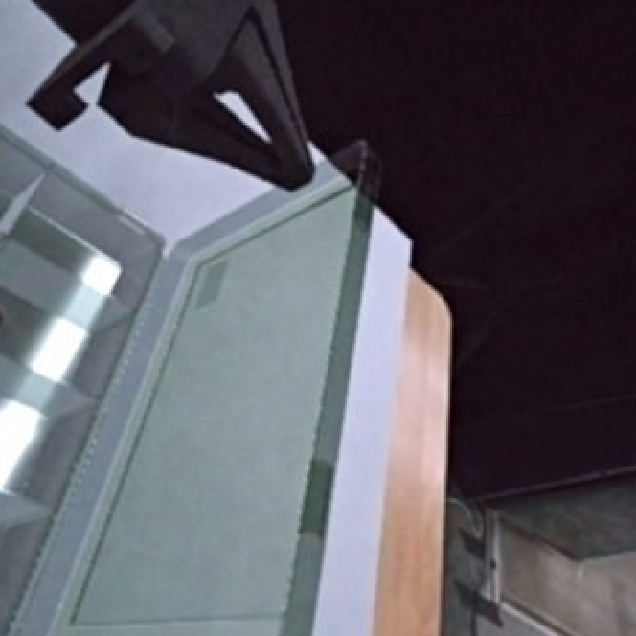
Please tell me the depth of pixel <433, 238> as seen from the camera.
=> approximately 5.5 ft
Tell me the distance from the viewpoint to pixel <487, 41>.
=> approximately 4.3 ft
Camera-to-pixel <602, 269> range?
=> approximately 4.5 ft
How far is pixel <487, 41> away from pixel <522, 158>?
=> approximately 1.0 ft
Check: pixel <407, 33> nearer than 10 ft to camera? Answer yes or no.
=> yes
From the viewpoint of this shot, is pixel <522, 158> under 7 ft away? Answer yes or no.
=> yes
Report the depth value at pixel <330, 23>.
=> approximately 4.4 ft
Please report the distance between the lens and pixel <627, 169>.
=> approximately 4.8 ft
